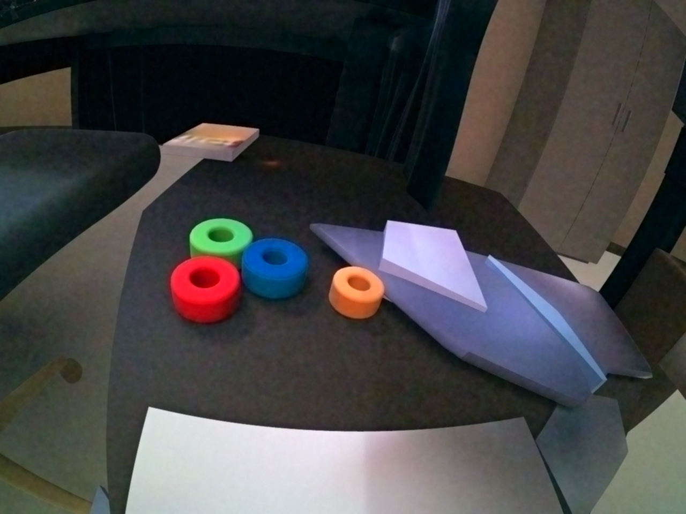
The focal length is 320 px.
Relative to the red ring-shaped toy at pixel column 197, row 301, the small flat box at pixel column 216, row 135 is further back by 8.2 inches.
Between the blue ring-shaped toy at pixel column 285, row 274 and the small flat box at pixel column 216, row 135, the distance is 10.5 inches.
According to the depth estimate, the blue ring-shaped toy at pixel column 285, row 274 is 6.2 inches from the camera.
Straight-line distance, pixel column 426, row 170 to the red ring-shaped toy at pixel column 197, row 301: 10.0 inches.
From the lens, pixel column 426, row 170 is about 12.0 inches away.
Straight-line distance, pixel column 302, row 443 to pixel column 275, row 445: 0.4 inches.
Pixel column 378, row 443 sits 4.0 inches from the camera.
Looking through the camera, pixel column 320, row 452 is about 3.7 inches away.
